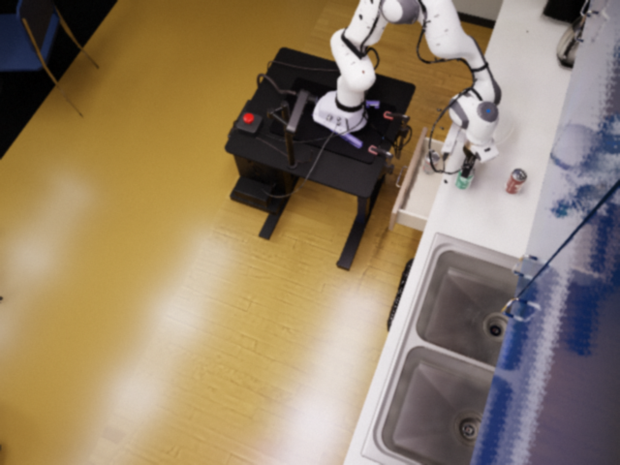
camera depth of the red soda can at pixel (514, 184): 2.03 meters.
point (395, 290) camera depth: 2.86 meters.
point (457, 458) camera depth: 1.82 meters.
